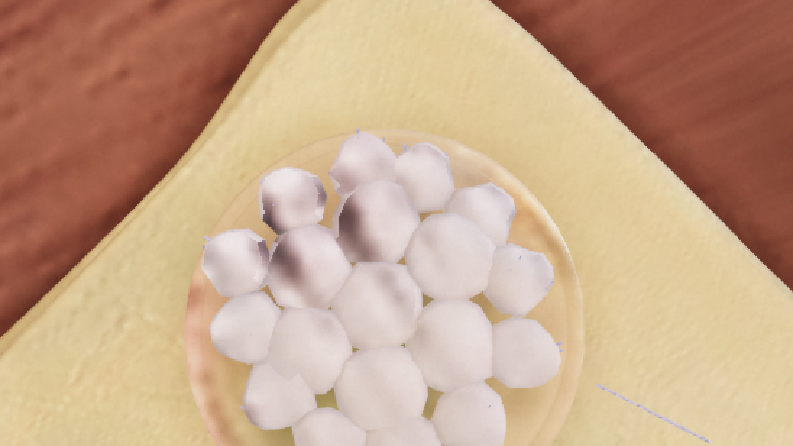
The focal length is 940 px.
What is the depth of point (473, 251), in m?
0.082
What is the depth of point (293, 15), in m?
0.124
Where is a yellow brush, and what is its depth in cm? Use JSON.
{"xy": [314, 293], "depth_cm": 8.3}
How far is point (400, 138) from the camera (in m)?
0.100
